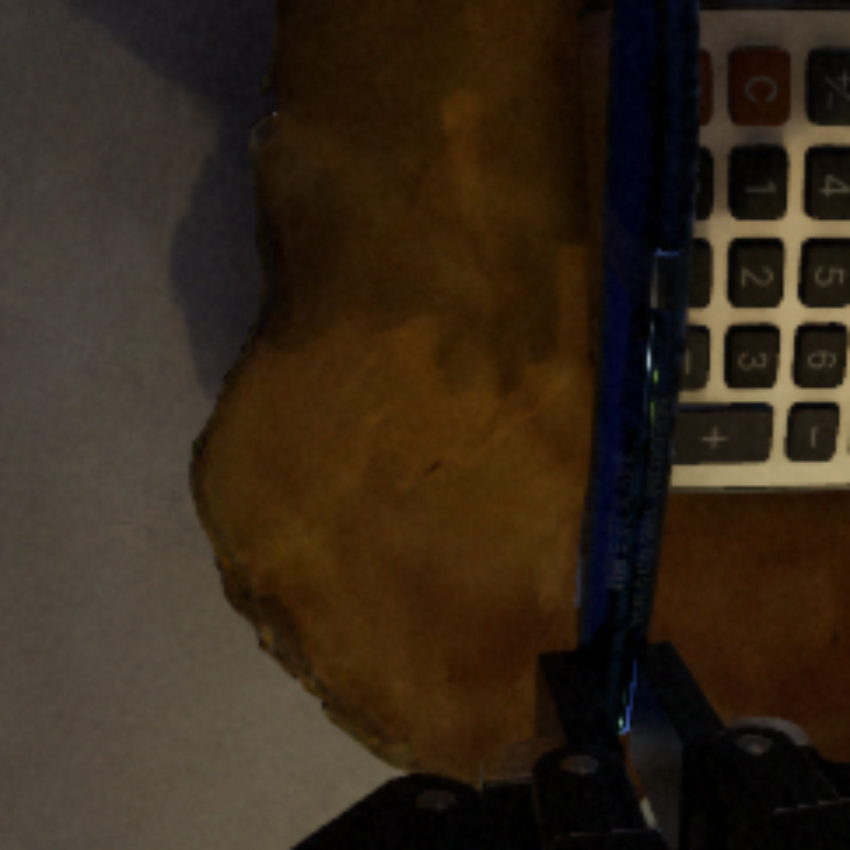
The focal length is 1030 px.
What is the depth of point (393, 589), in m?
0.213
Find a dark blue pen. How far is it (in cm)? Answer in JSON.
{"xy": [648, 57], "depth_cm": 10.2}
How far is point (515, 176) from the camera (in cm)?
18.6
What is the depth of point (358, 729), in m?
0.217
